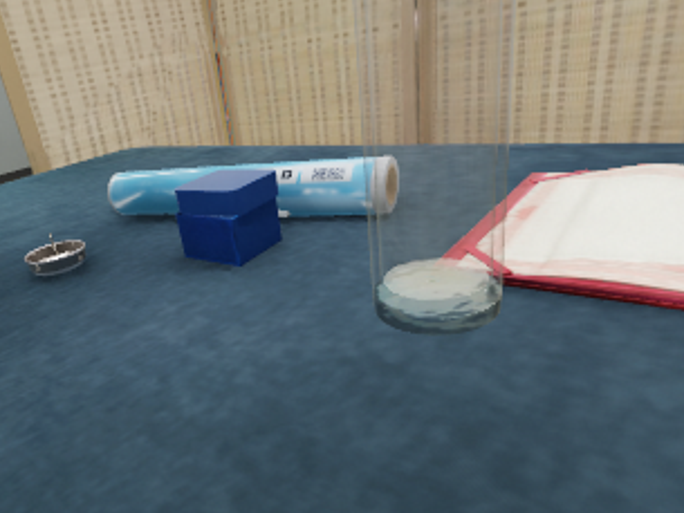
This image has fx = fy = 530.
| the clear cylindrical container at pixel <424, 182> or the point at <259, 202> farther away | the point at <259, 202> |
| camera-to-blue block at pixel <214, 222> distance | 389 mm |
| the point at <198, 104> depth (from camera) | 1237 mm |
